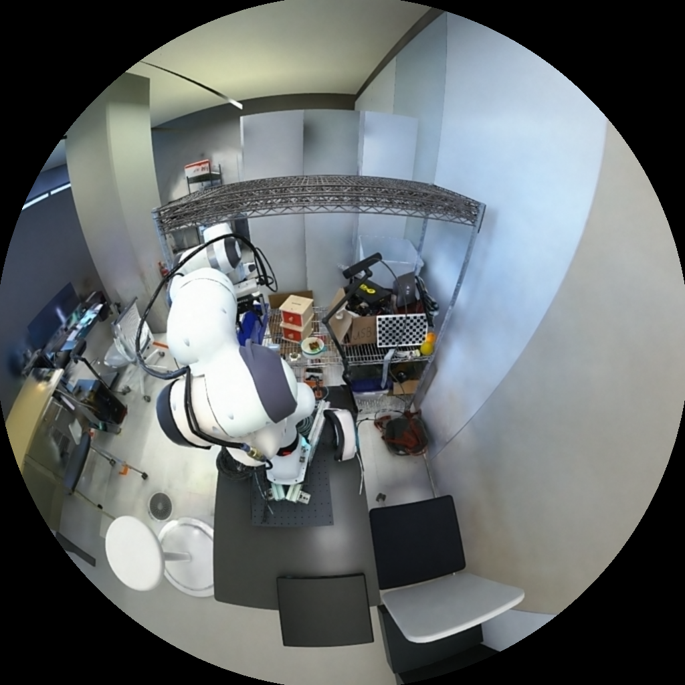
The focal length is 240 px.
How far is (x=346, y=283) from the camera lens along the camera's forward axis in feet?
7.48

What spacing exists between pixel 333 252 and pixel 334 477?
1.79m

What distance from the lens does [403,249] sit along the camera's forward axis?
1865 millimetres

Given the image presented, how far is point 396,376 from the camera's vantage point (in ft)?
5.64

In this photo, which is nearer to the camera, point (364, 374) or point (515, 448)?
point (515, 448)

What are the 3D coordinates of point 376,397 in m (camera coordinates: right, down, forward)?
(0.258, 0.422, 1.787)

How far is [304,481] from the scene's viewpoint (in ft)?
2.49

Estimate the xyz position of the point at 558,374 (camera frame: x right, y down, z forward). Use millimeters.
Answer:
(730, 108, 573)

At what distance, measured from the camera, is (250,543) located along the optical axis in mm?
612

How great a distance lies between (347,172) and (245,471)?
1.97 meters

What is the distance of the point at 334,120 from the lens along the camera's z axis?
1.23 meters

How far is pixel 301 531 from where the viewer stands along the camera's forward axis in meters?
0.67

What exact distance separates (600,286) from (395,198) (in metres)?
0.75

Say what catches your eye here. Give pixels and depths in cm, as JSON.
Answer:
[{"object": "wooden box", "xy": [299, 306], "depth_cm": 131.4}, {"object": "dark grey rectangular panel", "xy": [319, 604], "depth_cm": 43.6}, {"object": "white headset", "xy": [338, 417], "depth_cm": 86.5}, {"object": "rucksack", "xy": [407, 443], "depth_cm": 151.7}, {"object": "round footed stool", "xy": [194, 550], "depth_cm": 92.0}]

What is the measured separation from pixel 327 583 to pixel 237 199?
1338 millimetres

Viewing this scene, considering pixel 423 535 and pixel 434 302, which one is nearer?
pixel 423 535

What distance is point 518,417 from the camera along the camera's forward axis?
0.76 meters

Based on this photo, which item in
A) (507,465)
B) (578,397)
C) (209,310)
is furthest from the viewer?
(507,465)
